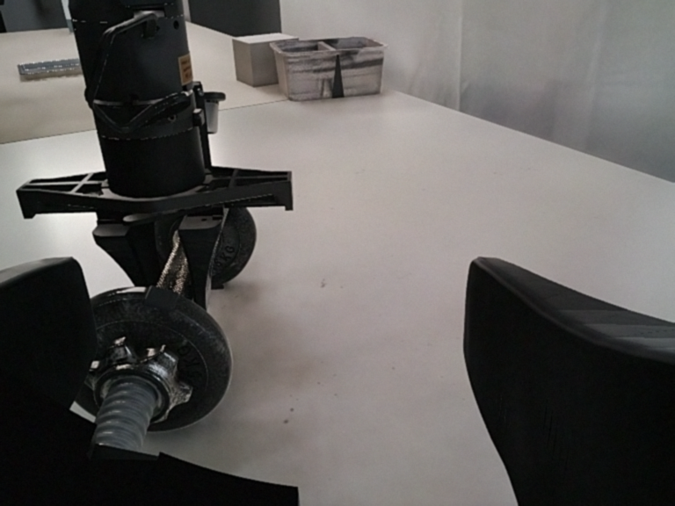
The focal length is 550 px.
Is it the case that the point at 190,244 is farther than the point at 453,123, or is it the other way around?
the point at 453,123

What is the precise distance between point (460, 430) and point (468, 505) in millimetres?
49

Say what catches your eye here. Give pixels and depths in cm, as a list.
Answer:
- long thin grey slab (39, 68): 133.7 cm
- lunch box (304, 63): 96.5 cm
- silver star nut (98, 376): 27.7 cm

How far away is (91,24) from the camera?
26.8 cm

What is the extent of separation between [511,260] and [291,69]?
0.631m

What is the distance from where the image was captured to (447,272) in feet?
1.540

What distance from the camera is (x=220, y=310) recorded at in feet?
1.404

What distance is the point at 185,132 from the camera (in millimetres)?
310

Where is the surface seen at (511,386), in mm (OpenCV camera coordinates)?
(26, 20, 83)

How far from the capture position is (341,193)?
0.624 metres

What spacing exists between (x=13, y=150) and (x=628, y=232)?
2.619ft

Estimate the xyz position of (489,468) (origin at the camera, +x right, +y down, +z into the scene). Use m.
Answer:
(0.081, 0.115, 0.294)

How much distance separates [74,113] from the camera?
0.960 metres

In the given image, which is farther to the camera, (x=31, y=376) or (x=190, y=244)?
(x=190, y=244)

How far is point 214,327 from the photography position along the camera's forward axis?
0.291 m

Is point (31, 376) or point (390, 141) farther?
point (390, 141)

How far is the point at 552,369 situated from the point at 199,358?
25.1cm

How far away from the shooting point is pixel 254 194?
33.0 centimetres
